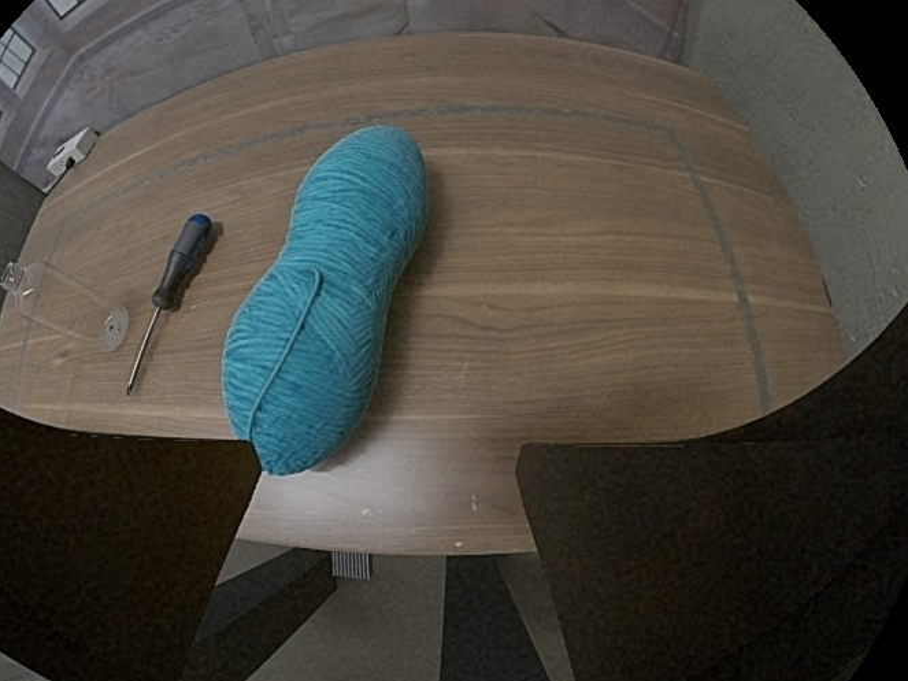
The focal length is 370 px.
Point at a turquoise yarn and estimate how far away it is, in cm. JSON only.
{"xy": [318, 340], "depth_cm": 21.7}
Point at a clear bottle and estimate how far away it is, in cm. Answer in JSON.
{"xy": [76, 307], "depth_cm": 25.8}
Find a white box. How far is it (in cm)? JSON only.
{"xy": [82, 147], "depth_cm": 46.2}
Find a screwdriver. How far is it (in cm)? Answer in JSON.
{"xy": [202, 229], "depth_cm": 32.9}
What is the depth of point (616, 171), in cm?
32.9
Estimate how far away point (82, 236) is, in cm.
40.6
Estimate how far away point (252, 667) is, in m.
0.494
